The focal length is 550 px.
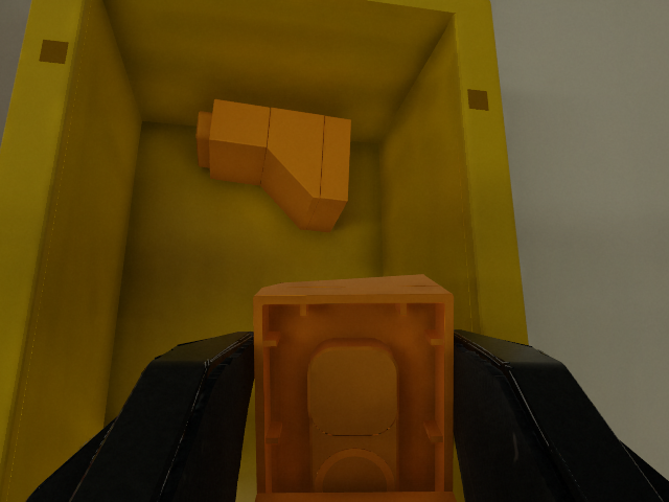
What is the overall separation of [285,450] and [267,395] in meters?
0.011

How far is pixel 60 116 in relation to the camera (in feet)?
0.408

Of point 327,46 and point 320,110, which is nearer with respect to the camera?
point 327,46

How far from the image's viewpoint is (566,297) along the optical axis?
221mm

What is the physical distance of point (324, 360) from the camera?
0.080 metres

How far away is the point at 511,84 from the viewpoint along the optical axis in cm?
24.9

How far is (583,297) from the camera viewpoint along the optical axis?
22.2cm

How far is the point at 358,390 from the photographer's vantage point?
80 mm

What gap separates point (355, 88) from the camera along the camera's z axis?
18.8cm

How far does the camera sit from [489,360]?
6.6 cm

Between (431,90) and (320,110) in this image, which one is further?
(320,110)

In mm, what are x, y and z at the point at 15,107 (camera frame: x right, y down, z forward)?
(-71, -32, 123)

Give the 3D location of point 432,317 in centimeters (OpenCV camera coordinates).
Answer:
(1.5, 1.0, 8.6)

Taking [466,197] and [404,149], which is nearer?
[466,197]

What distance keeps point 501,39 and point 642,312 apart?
0.137 metres

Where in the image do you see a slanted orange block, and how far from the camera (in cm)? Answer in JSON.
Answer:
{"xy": [266, 153], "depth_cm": 18.1}

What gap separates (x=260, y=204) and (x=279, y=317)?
123 mm

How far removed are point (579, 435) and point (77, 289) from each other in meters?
0.129
